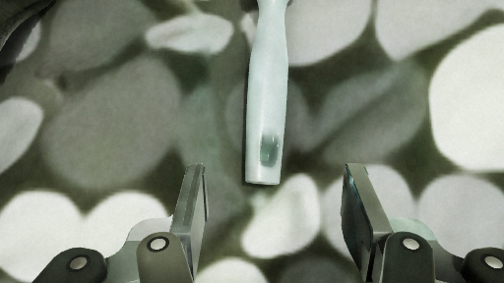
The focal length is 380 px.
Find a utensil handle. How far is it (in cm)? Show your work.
Position in the image: (272, 60)
Opposite edges: (248, 90), (287, 92)
Size in pixels = sqrt((287 - 248)^2 + (92 - 90)^2) = 39 px
Physical size ≈ 2.3 cm
Distance from the camera = focal length * physical size / size in pixels = 380 * 2.3 / 39 = 22.4 cm
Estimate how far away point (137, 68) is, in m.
0.242
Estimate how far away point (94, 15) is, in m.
0.263
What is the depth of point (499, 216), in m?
0.206
